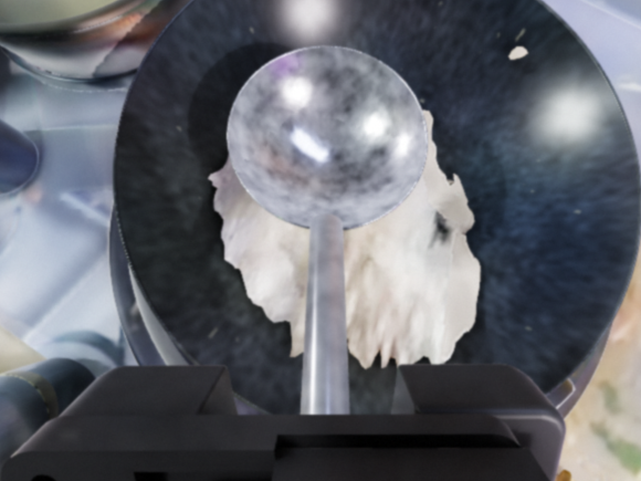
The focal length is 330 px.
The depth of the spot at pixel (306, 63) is 22 cm.
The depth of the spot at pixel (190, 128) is 26 cm.
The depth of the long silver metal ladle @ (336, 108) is 24 cm.
